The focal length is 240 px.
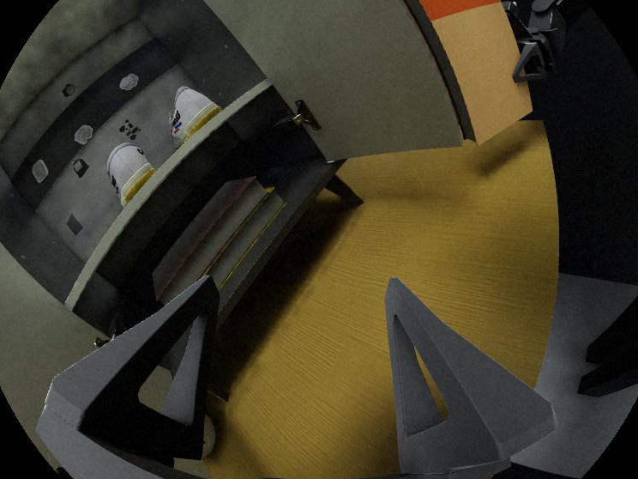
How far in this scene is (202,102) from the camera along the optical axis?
0.992ft

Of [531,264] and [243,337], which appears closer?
[531,264]

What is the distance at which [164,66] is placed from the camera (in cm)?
41.9

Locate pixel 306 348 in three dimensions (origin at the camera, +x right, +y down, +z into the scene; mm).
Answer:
(-20, 174, 362)

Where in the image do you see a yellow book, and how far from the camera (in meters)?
(238,247), 0.394 meters

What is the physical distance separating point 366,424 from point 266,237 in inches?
12.46

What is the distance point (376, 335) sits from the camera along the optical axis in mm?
313

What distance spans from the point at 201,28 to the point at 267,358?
0.65 metres

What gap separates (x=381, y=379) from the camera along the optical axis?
0.872 ft

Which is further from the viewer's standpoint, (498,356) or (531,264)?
(531,264)

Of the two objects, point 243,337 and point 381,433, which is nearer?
point 381,433

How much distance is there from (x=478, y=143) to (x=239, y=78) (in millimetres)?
458

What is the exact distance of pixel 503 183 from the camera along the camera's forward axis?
33.1 cm

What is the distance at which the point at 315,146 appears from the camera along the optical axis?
468 millimetres

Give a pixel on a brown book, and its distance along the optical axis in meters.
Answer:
(239, 203), 0.383 meters

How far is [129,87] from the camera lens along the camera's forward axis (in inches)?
14.91

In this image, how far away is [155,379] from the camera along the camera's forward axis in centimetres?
24.5

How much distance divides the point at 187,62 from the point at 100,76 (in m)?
0.23

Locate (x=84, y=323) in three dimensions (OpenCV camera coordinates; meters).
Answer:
(-0.314, 0.112, 0.205)
